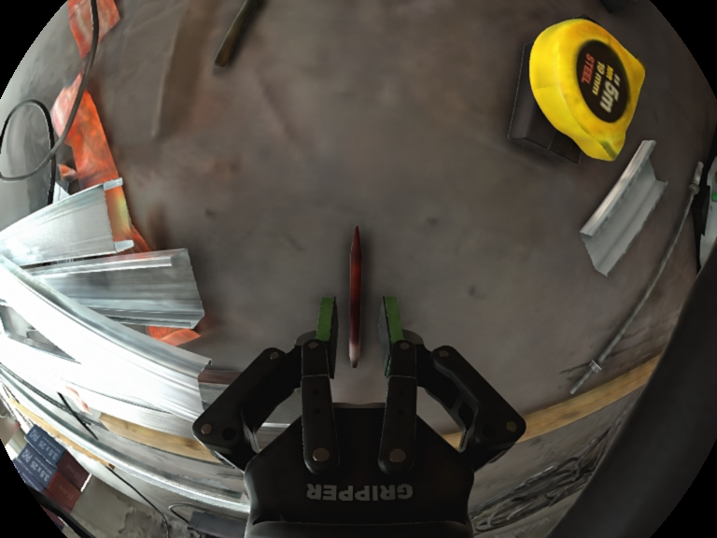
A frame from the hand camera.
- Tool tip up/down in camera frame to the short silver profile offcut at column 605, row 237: Up
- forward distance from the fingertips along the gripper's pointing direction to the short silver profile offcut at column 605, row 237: 1.9 centimetres
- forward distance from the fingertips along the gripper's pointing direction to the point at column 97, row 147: 2.4 centimetres
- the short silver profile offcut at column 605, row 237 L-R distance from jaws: 20.8 centimetres to the right
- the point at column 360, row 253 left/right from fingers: 0.1 centimetres to the right
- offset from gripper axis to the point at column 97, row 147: 20.5 centimetres to the left; 12.7 centimetres up
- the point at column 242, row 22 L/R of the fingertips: Left
